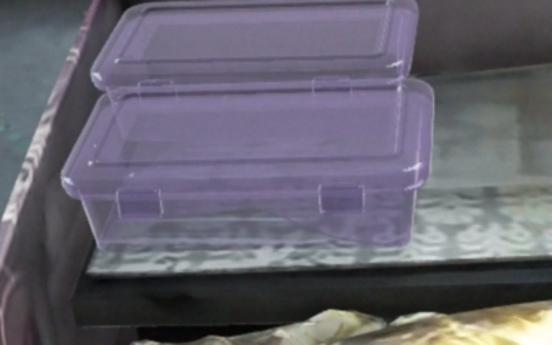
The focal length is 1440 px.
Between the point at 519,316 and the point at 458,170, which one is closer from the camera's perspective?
the point at 519,316

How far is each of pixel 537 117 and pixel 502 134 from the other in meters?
0.02

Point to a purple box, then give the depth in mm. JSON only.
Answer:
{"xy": [348, 166], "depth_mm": 427}

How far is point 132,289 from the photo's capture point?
17.33 inches

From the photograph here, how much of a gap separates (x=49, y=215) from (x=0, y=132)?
4.975ft

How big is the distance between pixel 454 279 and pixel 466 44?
0.17 m

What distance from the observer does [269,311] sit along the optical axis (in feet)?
1.44

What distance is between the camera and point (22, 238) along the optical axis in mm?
442

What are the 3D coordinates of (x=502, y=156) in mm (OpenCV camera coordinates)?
(76, -5, 488)

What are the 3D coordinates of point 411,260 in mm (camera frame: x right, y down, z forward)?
(41, 27, 435)

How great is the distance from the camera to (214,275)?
0.44 meters

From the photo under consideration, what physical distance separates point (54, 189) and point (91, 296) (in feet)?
0.16

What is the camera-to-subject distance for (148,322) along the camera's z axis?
1.456 feet

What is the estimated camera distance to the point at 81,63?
1.677 ft

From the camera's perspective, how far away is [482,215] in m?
0.46

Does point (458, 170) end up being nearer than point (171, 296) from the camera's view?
No

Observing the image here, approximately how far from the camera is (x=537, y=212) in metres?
0.45
